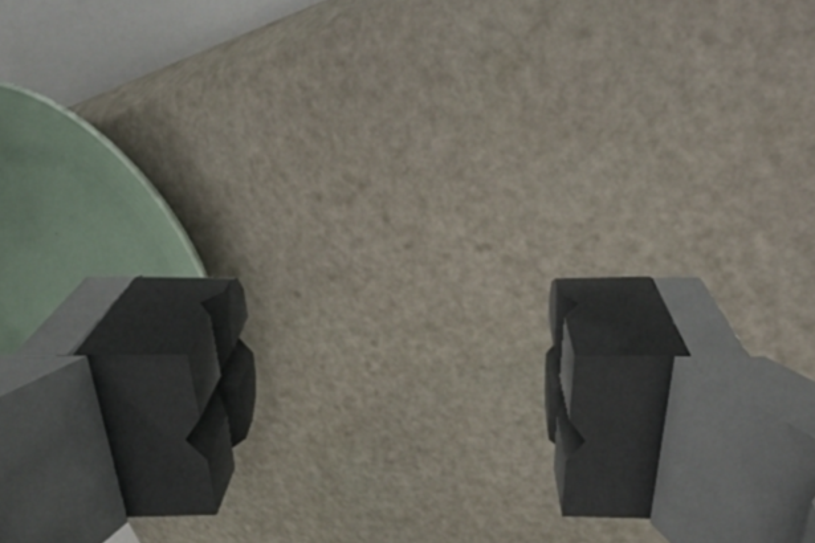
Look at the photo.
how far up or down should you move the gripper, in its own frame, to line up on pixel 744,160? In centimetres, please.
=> down: 2.4
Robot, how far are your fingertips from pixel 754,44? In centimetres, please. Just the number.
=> 15.3
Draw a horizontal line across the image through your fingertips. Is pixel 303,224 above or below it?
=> above
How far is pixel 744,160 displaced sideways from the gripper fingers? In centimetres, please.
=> right: 8.3
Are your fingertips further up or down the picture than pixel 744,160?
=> down
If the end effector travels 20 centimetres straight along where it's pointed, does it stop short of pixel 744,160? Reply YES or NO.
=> NO
